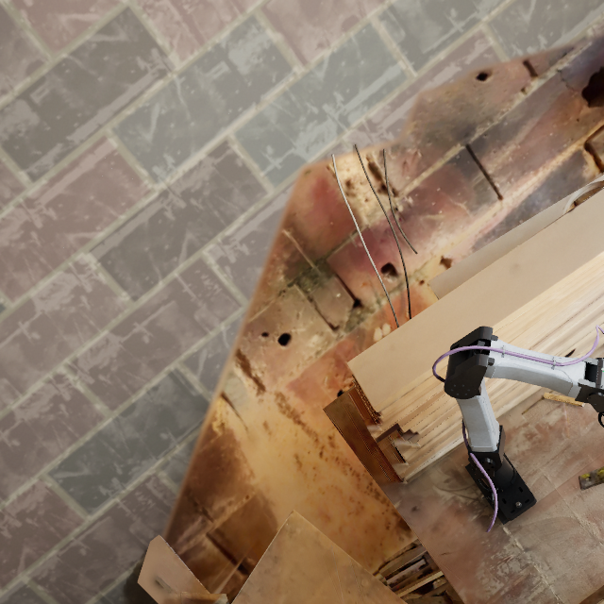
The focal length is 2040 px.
Prompt: From this vantage point, how far off is pixel (311, 531) in meters? Use a full sentence.
Response: In camera coordinates, pixel (311, 531) has a depth of 4.58 metres.

Prompt: please estimate depth for pixel (579, 389)
(in meters) Use a full sentence.
Response: Pixel (579, 389) appears at a camera distance of 3.75 metres.

Prompt: Kindly provide the distance between pixel (553, 248) and the wooden boards at (569, 329). (in meters) Use a full sentence.
Response: The vector from pixel (553, 248) to the wooden boards at (569, 329) has a length of 0.18 metres.

Prompt: What distance separates pixel (600, 246) from pixel (508, 336) in meters? Use a full sentence.
Response: Pixel (600, 246) and pixel (508, 336) sit about 0.26 metres from each other.

Prompt: Depth reading at pixel (553, 248) in meters? Use a full sentence.
Response: Relative to the camera, pixel (553, 248) sits at a depth of 4.15 metres.

